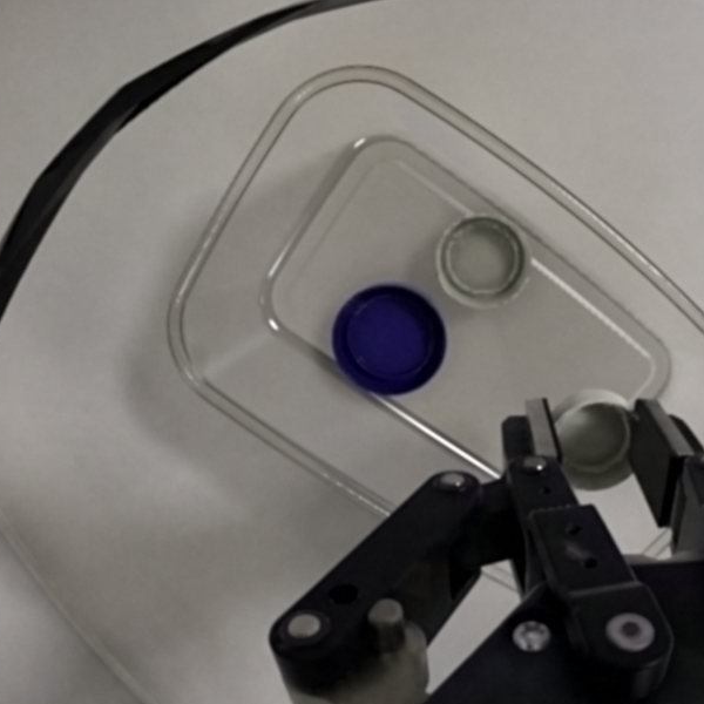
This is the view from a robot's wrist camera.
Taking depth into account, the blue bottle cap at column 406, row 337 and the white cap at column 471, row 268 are 35 mm apart.
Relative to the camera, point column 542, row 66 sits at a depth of 171 mm.
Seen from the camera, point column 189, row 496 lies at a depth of 252 mm.
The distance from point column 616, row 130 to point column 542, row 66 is 35 mm.
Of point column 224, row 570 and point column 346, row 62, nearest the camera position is point column 346, row 62.
